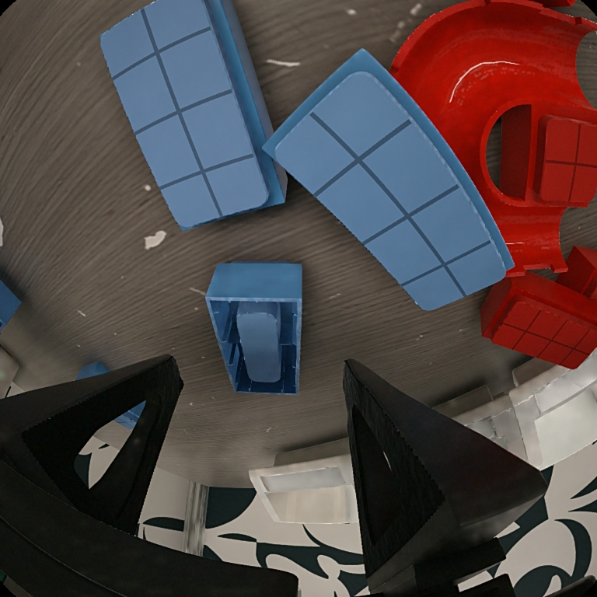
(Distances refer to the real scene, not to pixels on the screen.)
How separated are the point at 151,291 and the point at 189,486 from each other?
64.2cm

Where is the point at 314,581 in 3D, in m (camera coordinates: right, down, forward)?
(0.030, 0.525, 0.338)

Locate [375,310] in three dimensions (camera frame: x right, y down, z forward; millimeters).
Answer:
(35, 6, 127)

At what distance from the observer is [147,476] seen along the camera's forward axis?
7.0 cm

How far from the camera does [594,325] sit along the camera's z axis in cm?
7.9

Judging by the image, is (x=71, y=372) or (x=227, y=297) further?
(x=71, y=372)

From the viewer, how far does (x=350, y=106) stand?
0.042m

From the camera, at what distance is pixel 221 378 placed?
0.555 ft

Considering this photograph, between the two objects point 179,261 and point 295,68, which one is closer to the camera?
point 295,68

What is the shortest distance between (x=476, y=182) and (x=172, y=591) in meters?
0.111

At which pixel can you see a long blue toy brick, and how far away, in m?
(197, 135), 0.054 m

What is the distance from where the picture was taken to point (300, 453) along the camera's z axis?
9.90 inches

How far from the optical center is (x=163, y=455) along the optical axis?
33.8 cm

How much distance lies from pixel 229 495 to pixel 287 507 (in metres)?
0.394

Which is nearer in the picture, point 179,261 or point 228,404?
point 179,261

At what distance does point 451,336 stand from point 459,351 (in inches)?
0.78

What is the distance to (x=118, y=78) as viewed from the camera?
0.136 feet

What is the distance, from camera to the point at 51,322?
139 mm
